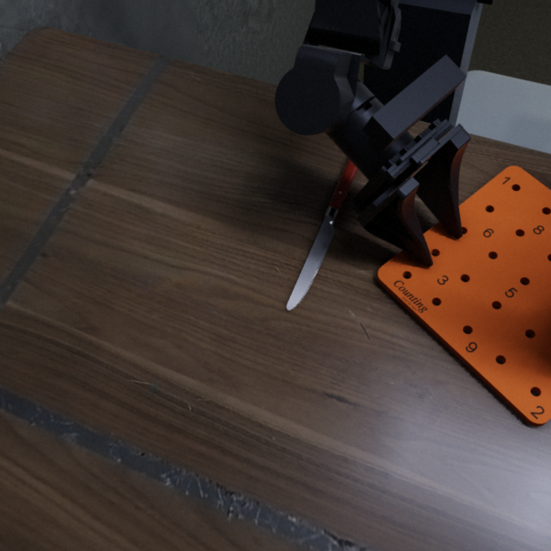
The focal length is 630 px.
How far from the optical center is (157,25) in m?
1.205

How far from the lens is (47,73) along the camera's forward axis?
0.844m

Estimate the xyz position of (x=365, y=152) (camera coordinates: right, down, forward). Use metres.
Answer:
(0.082, -0.113, 0.583)

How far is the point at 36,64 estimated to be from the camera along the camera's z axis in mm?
855

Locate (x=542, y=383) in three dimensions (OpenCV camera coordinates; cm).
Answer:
(23.8, 9.6, 57.0)

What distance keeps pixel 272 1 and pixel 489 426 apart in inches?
55.26

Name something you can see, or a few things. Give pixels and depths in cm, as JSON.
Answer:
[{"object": "knife", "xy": [297, 290], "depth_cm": 64.5}]

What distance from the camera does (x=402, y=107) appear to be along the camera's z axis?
505mm

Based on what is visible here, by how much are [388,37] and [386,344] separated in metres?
0.282

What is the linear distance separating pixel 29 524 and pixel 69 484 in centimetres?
4.7

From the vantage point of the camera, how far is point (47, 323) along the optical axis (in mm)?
657

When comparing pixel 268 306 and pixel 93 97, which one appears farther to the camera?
pixel 93 97

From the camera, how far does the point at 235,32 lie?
59.93 inches

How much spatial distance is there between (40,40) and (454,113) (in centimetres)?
66.7

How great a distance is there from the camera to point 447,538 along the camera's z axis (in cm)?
52.4

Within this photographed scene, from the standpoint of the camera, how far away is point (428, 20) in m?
0.854

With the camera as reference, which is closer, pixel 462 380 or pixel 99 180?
pixel 462 380
